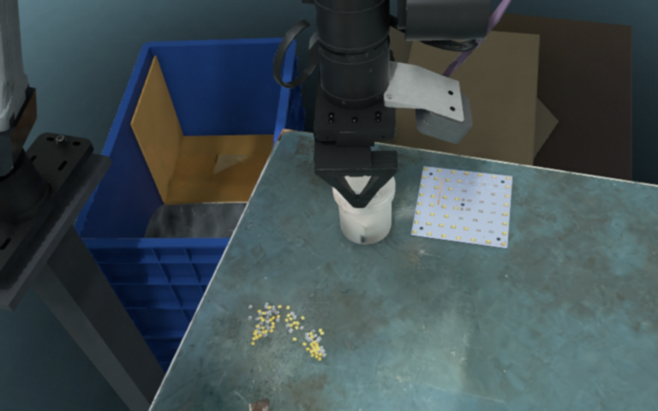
The white led circuit board at column 432, row 211 width?
A: 36.3 centimeters
B: 19.0 centimeters
C: 9.9 centimeters
C: 9.9 centimeters

What is the distance between the camera and the white led circuit board at column 432, row 211?
A: 70.3 centimeters
B: 41.5 centimeters
C: 24.5 centimeters
D: 14.5 centimeters
A: 70.3 centimeters

How far off is the white tub at column 360, row 234 from whoever took this picture?
A: 141.2 centimeters
B: 31.4 centimeters
C: 66.6 centimeters
C: 66.6 centimeters

Distance of the white tub at column 360, row 234 relative to the white led circuit board at column 432, row 211?
A: 5.7 centimeters
B: 9.1 centimeters
B: 9.1 centimeters

